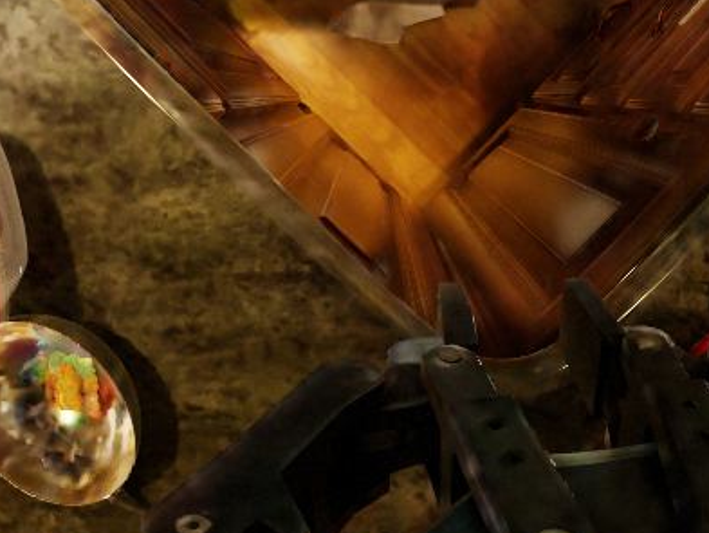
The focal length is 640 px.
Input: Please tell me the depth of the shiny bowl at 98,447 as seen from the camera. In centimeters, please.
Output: 38.5cm.
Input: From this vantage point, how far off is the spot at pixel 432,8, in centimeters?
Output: The depth is 116.9cm.
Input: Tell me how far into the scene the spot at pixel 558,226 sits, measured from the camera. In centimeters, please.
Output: Close to 59.3cm.
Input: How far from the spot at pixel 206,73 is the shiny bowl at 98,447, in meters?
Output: ~0.330m
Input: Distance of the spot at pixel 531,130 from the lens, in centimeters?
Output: Around 92.3cm.
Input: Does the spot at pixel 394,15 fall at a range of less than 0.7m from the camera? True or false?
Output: False
